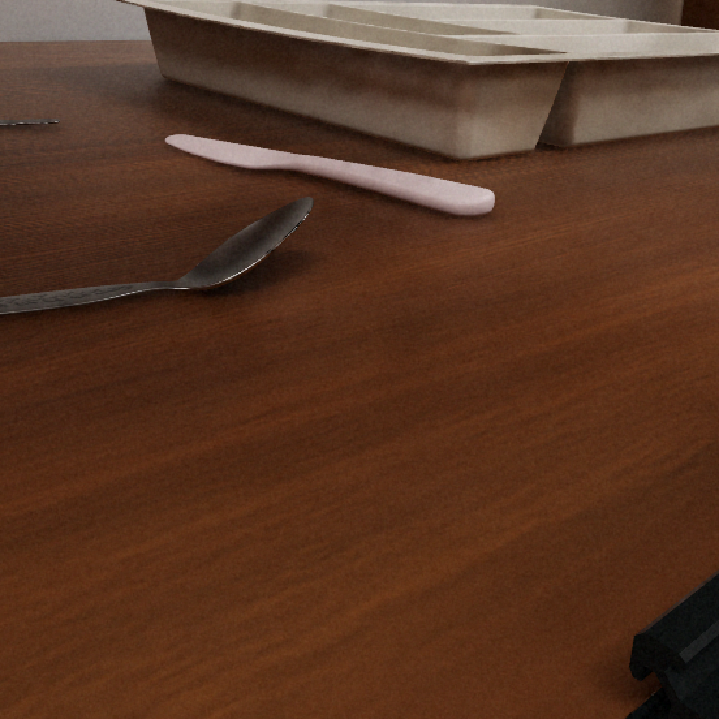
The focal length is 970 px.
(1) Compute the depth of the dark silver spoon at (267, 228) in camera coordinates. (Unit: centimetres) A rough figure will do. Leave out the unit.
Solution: 28
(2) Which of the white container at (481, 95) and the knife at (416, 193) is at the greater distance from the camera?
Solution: white container
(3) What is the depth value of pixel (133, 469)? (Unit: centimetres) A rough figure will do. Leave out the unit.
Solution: 18
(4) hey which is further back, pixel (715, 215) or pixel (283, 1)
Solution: pixel (283, 1)
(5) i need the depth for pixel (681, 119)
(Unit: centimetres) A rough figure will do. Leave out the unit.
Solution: 55
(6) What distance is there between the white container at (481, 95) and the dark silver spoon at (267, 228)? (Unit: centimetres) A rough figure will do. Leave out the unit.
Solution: 18
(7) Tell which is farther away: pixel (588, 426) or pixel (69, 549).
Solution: pixel (588, 426)
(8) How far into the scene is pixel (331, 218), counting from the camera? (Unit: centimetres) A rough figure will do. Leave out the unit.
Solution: 35
